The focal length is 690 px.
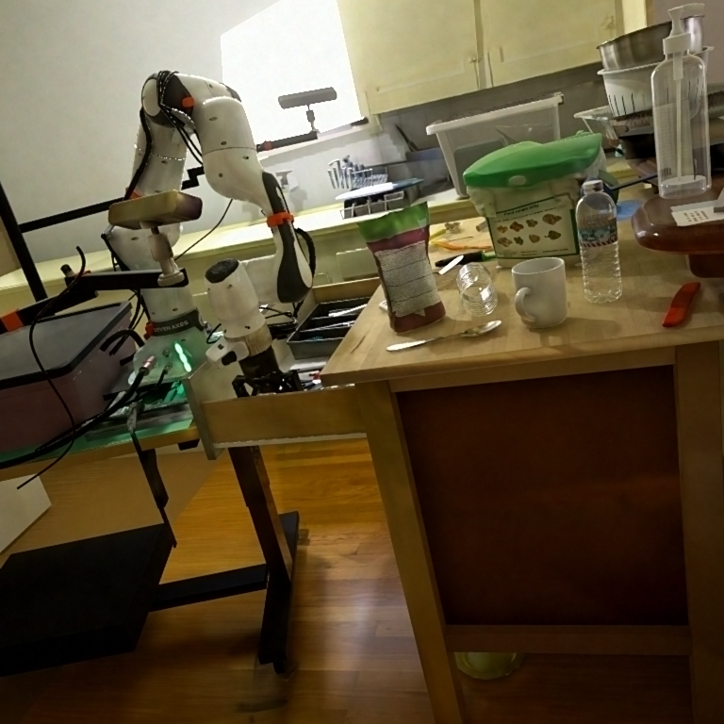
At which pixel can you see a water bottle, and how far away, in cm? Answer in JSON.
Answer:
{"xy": [604, 256], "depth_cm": 111.4}

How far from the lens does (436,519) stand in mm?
1335

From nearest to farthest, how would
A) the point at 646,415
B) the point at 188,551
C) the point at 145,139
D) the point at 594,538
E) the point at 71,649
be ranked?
the point at 646,415, the point at 594,538, the point at 145,139, the point at 71,649, the point at 188,551

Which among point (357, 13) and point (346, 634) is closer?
point (346, 634)

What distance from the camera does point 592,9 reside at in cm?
224.9

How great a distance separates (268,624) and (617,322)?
1205 mm

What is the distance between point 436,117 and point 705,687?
7.196 feet

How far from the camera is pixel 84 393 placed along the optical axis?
5.042ft

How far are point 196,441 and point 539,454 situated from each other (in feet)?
2.410

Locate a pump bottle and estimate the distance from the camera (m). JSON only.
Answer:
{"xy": [673, 150], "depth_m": 1.032}

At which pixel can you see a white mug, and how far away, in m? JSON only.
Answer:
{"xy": [538, 287], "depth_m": 1.066}

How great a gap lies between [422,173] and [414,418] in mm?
1843

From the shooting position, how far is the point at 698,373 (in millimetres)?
1064

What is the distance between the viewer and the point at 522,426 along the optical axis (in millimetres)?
1212

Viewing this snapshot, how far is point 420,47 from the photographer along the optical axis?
2412mm

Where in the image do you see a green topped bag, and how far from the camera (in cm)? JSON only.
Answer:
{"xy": [420, 296], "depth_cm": 121.6}

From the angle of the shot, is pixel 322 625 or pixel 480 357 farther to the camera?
pixel 322 625

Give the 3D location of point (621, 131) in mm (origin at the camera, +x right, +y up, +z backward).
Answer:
(650, 577, -1722)

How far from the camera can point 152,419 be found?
1.492 m

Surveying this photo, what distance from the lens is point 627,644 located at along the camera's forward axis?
131.7cm

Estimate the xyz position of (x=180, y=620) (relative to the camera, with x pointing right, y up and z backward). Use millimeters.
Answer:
(-536, -764, -2033)
